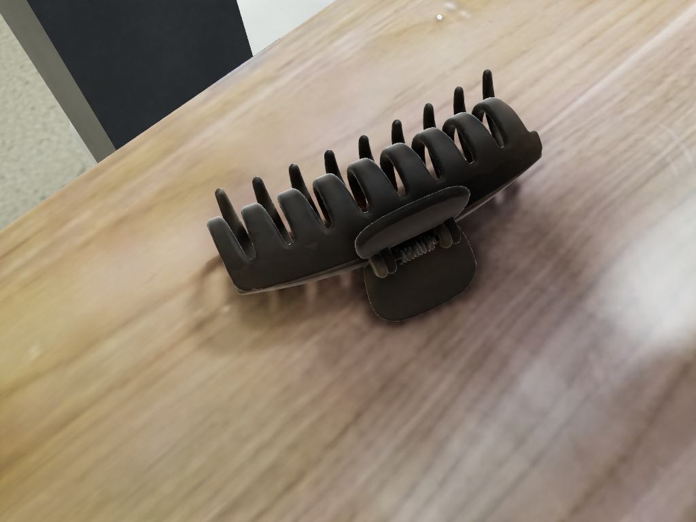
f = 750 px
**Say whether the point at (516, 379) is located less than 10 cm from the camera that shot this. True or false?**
false

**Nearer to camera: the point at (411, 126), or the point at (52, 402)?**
the point at (52, 402)

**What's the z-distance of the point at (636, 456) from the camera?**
21.4 cm

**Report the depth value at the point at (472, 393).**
22.9 cm

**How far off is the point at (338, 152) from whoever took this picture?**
28.0 cm

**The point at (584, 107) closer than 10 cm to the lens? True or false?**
false

